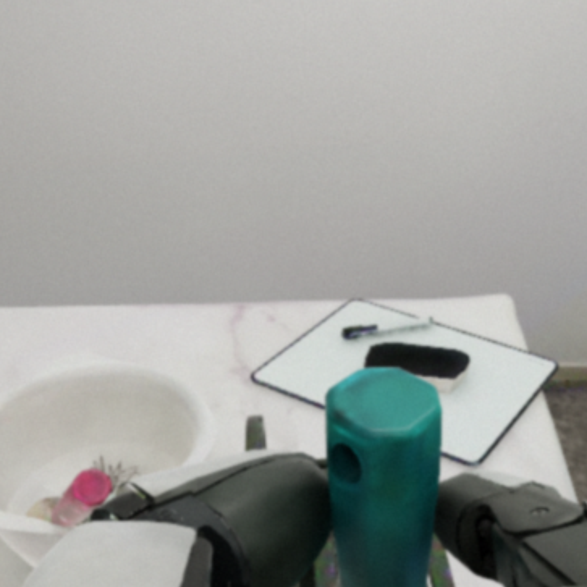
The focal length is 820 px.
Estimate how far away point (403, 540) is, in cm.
17.1
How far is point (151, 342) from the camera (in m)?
1.017
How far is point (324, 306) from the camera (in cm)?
109.2
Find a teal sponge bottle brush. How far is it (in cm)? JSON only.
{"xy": [367, 432], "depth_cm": 15.5}
